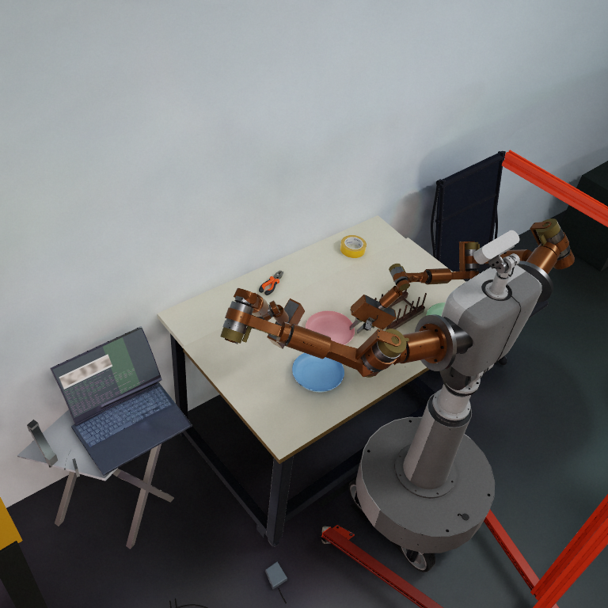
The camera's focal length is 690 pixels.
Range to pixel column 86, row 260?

Roughly 2.33 m.

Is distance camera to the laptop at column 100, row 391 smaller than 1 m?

No.

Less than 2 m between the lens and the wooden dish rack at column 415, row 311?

No.

